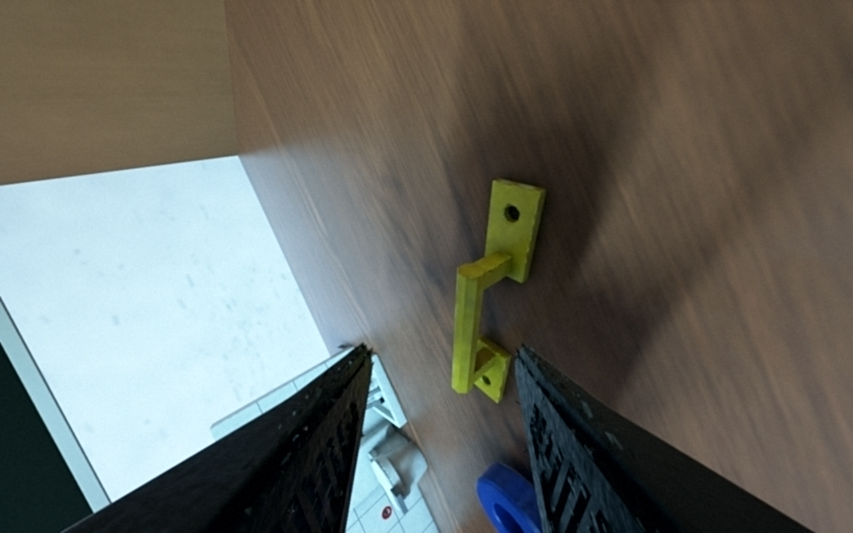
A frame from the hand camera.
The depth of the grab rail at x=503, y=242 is 12.5 centimetres.
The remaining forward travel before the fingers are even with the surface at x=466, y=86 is 6.9 centimetres.
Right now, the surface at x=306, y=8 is 24.5 centimetres from the gripper tips.
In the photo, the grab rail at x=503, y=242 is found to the right of the gripper.
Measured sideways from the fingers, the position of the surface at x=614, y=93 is 4.8 centimetres to the right.
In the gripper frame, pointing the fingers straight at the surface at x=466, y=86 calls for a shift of 0.8 centimetres to the right and 8.7 centimetres up.
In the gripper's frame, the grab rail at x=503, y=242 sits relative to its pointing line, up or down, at 2.4 centimetres up.
